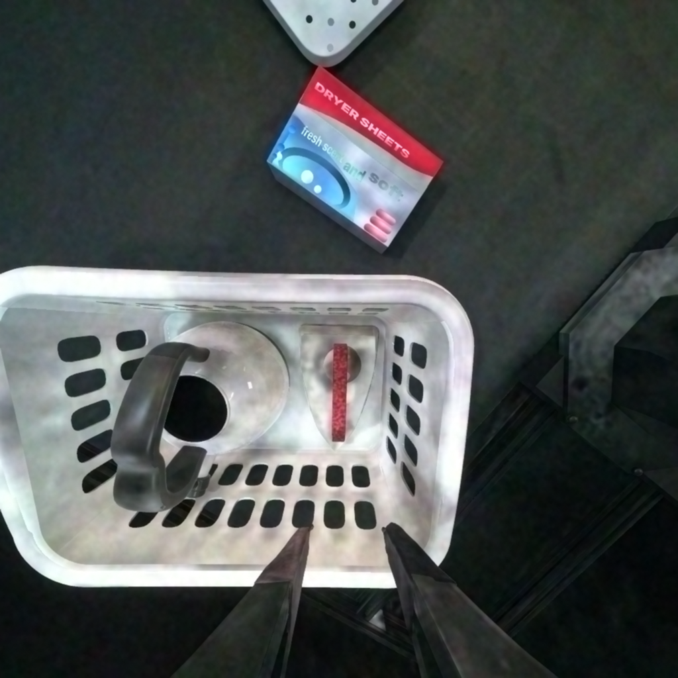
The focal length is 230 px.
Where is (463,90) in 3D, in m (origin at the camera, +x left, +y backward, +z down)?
(-0.110, -0.201, -0.220)

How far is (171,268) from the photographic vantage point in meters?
0.222

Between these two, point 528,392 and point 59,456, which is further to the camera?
point 528,392

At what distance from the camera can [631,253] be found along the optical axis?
191 millimetres

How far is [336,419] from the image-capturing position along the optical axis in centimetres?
16.4

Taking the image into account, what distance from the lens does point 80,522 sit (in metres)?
0.161

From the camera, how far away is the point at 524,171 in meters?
0.212

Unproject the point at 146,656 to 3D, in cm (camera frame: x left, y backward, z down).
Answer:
(15.1, -17.8, 24.9)

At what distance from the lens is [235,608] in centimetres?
6.3

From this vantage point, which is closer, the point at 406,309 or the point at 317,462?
the point at 406,309

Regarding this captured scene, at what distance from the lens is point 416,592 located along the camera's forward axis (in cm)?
6.8

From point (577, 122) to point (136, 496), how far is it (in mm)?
439

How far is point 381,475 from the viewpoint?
0.214 meters

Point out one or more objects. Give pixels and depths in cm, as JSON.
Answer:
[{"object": "rounded handled container", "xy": [220, 379], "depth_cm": 16.7}]

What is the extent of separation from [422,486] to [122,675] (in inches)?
10.22

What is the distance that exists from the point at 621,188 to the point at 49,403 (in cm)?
49.4

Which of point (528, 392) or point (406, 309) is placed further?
point (528, 392)

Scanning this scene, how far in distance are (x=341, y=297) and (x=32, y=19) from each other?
1.186 feet
